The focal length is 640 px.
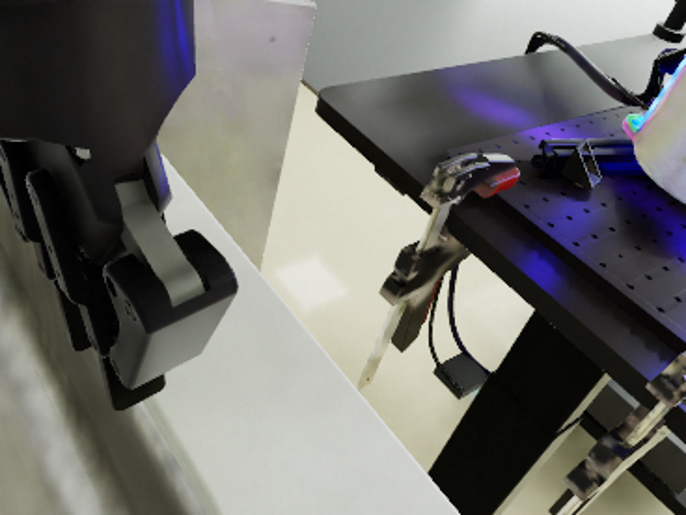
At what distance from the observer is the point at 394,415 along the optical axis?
1.402 m

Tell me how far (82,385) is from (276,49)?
612 mm

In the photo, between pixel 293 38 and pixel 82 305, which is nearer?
pixel 82 305

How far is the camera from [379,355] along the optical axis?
62.5cm

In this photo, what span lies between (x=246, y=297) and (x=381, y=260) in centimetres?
140.4

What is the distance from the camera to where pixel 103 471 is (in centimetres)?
39.8

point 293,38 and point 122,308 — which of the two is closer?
point 122,308

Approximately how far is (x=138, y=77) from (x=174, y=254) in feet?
0.143

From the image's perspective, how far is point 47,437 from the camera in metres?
0.424

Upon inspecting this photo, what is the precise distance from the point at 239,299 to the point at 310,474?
11.7 cm

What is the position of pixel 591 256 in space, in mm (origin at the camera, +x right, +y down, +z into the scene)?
(189, -1, 505)

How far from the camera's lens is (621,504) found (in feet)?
4.512

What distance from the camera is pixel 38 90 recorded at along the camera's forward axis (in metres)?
0.136

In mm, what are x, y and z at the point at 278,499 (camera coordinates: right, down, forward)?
(-30, 111, 294)

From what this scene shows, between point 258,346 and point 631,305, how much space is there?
0.281 m

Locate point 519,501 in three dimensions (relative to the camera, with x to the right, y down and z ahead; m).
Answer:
(0.353, 0.490, 1.321)

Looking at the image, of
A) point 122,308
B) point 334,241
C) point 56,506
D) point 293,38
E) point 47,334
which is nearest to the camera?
point 122,308

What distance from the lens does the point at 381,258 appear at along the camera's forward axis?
1.782 metres

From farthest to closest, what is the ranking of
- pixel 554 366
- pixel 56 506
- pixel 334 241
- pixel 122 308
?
pixel 334 241 → pixel 554 366 → pixel 56 506 → pixel 122 308

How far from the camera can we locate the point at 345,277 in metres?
1.692

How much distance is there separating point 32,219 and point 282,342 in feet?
0.601

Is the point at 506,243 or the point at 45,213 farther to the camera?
the point at 506,243

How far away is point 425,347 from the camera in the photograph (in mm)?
1572
